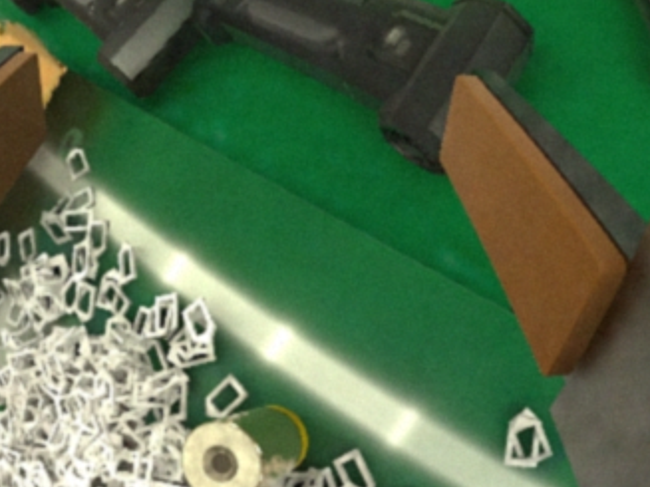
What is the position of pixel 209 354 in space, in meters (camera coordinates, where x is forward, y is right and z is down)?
(0.219, -0.045, 0.045)

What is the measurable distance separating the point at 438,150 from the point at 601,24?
109 millimetres

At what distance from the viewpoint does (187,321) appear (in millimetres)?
214

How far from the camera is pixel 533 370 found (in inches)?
7.27

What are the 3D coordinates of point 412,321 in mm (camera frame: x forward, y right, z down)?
(203, 32, 28)

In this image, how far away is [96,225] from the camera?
0.26 meters

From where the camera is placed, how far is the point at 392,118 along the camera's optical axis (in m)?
0.20

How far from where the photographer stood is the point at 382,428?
0.20 metres

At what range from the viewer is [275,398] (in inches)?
8.27

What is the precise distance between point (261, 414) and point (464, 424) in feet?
0.23

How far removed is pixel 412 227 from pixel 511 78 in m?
0.07

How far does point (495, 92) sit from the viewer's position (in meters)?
0.07

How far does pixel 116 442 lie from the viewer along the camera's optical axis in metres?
0.21

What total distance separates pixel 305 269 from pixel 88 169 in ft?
0.43

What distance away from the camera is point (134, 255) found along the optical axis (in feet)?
0.79

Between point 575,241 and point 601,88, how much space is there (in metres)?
0.20

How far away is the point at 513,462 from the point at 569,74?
15.9cm

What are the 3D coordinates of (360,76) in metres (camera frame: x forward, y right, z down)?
(0.220, 0.015, -0.067)
